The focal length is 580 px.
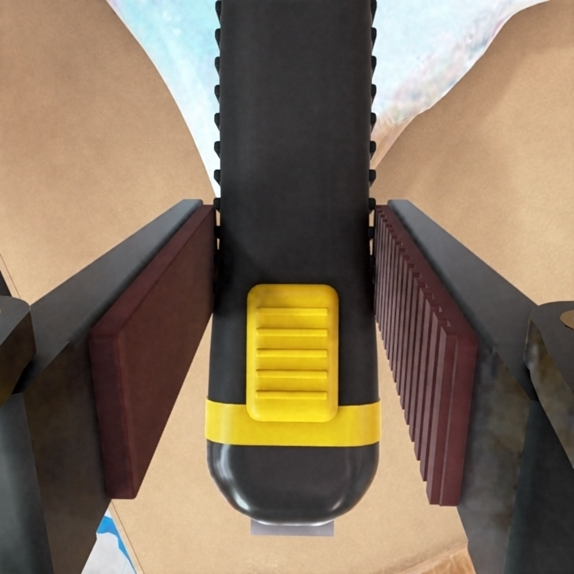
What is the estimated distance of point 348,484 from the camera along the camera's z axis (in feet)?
0.38

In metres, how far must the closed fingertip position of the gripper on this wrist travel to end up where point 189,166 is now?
0.16

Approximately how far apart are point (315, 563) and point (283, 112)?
225 millimetres

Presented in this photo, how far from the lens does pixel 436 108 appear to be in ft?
0.88

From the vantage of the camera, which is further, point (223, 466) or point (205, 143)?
point (205, 143)

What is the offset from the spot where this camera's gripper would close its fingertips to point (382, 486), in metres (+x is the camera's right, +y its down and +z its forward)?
(0.043, 0.100, 0.142)

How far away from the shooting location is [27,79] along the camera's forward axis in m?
0.27

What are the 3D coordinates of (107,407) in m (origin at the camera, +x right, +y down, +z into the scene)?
(-0.019, 0.013, 0.062)

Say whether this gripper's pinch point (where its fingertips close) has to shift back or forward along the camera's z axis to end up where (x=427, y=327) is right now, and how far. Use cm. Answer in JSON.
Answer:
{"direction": "back", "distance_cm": 5.9}

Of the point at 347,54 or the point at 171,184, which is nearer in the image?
the point at 347,54

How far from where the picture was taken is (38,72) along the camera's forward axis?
0.27m

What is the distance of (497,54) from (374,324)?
0.671 feet

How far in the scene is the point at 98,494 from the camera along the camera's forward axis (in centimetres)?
6.3

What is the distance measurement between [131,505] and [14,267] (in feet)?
0.41

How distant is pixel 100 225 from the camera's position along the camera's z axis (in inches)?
10.75

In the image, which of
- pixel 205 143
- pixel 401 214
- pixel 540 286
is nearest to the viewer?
pixel 401 214

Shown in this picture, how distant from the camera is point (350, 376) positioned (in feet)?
0.38

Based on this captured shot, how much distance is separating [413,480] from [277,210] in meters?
0.20

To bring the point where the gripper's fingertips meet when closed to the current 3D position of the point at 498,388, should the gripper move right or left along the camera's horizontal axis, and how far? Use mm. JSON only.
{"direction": "right", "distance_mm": 17}

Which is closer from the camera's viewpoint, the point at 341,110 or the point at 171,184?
the point at 341,110

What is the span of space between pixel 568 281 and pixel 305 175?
198 millimetres

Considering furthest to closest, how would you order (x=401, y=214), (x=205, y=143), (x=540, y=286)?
1. (x=540, y=286)
2. (x=205, y=143)
3. (x=401, y=214)

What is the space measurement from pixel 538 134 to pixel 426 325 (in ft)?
0.77

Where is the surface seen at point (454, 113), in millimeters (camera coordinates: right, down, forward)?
(78, -81, 269)

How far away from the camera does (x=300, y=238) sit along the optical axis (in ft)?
0.38

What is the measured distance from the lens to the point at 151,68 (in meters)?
0.27

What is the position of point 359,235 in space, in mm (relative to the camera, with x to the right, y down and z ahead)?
(15, -10, 117)
